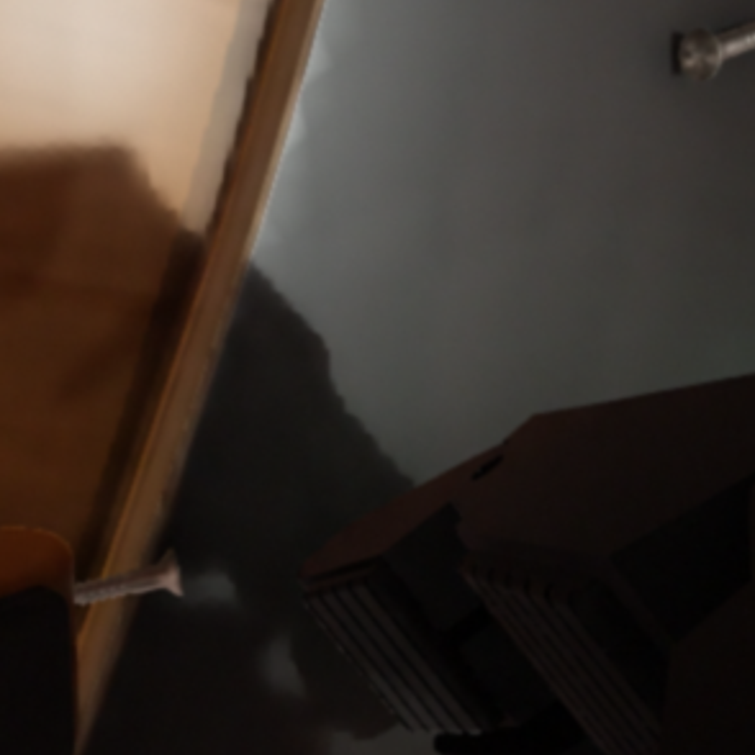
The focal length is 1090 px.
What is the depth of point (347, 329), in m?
0.145
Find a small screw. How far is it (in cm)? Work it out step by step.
Pixel: (150, 576)
Endpoints: (87, 581), (179, 572)
Apparent size = √((179 - 87)² + (581 - 572)²) = 92 px
Real size ≈ 1.3 cm
Depth = focal length · real size / apparent size = 1090 · 1.3 / 92 = 15.4 cm
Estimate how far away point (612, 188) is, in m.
0.152
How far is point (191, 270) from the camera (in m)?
0.145
